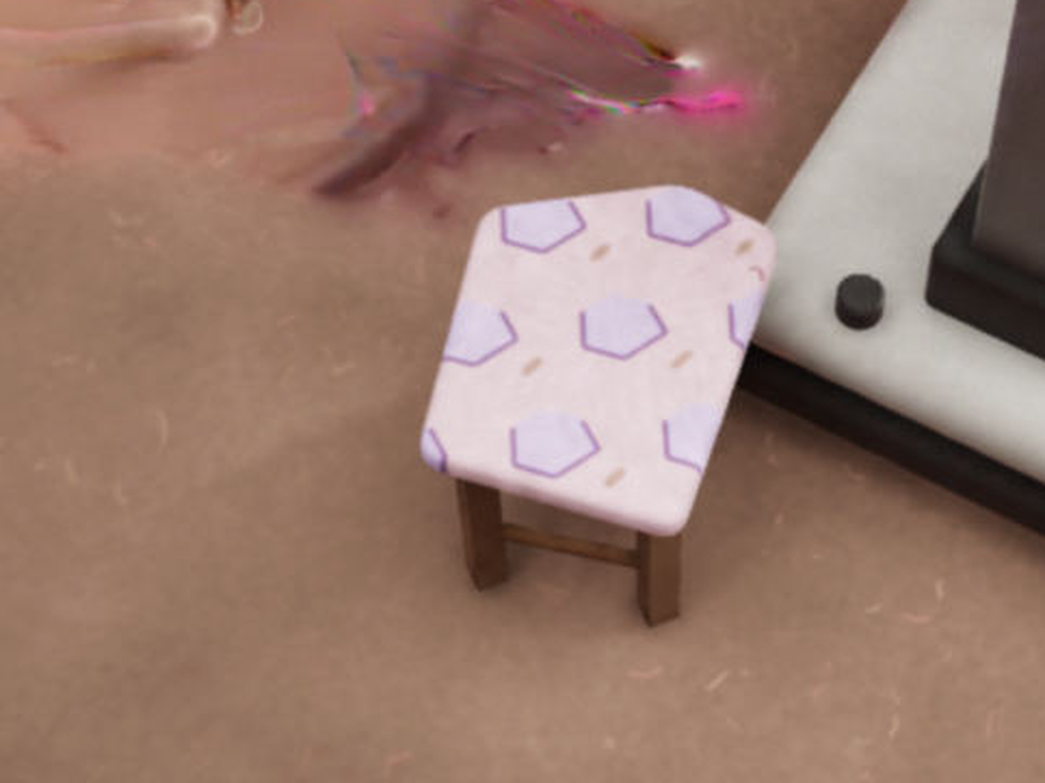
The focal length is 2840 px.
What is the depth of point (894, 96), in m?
2.446
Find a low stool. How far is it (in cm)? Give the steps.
Location: (656, 327)
Endpoints: (542, 549), (642, 188)
Size in the image = √((642 - 542)² + (549 - 188)²) = 375 px
Real size ≈ 30.9 cm
Depth = focal length × real size / size in the image = 2840 × 30.9 / 375 = 234.0 cm
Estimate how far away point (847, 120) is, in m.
2.440
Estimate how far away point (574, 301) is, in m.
2.248
